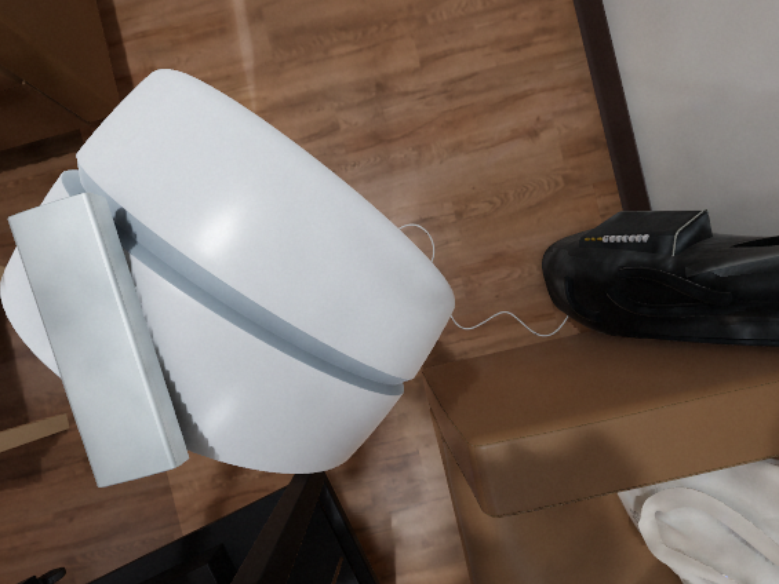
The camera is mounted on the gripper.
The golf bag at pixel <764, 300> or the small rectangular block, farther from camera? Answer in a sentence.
The more distant is the golf bag.
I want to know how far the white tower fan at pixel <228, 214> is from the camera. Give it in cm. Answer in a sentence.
I'd say 12.1cm.
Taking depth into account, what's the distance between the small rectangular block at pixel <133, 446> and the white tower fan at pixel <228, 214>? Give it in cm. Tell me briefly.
About 8.0cm apart.
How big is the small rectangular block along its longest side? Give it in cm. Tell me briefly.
8.9cm, roughly.
